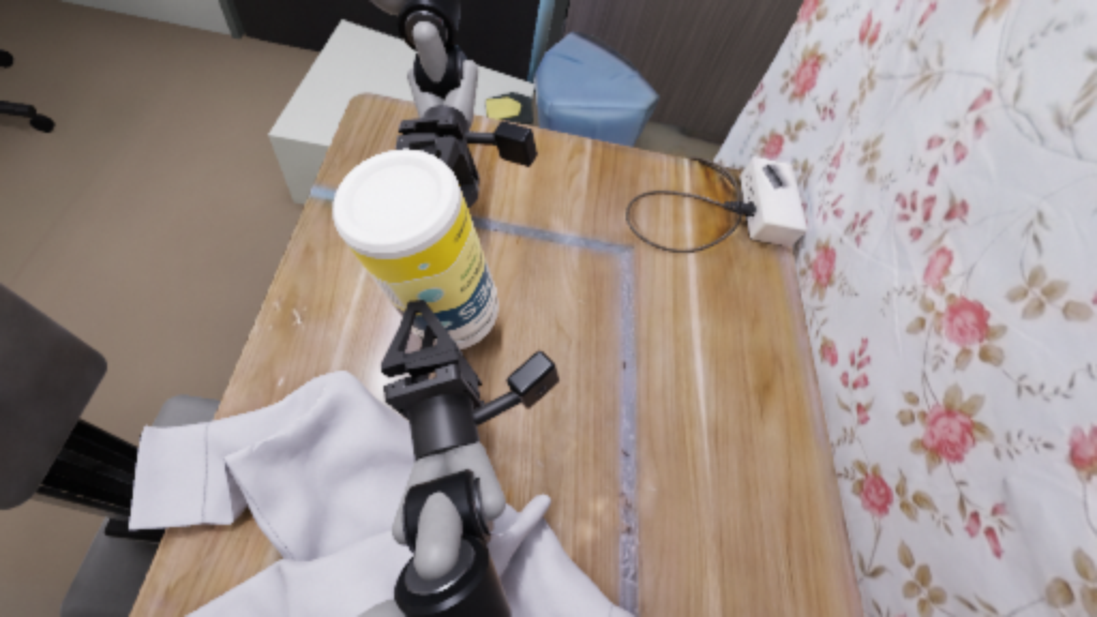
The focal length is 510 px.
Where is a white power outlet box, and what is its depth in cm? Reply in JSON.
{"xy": [765, 189], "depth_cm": 80.2}
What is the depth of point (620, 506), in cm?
57.5
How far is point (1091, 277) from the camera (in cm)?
39.8
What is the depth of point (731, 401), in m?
0.664
